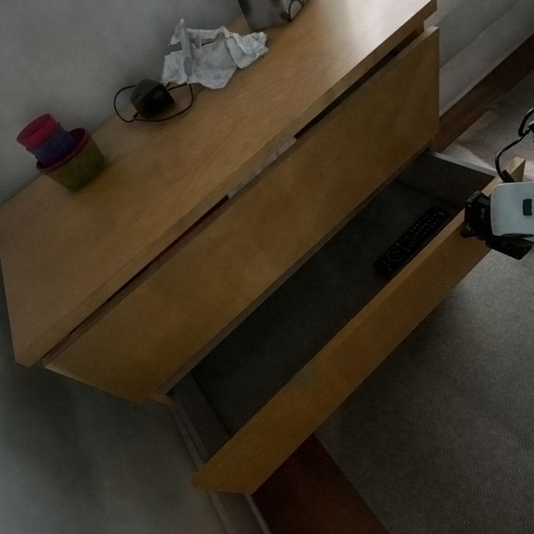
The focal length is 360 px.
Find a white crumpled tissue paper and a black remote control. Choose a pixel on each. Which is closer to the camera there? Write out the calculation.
White crumpled tissue paper: at (219, 67), depth ≈ 70.4 cm
Black remote control: at (418, 231), depth ≈ 82.2 cm
Depths: 70.4 < 82.2
Closer: white crumpled tissue paper
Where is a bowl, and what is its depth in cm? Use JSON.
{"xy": [78, 133], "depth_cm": 70.1}
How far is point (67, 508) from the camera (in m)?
0.48
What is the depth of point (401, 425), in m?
0.91
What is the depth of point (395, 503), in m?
0.82
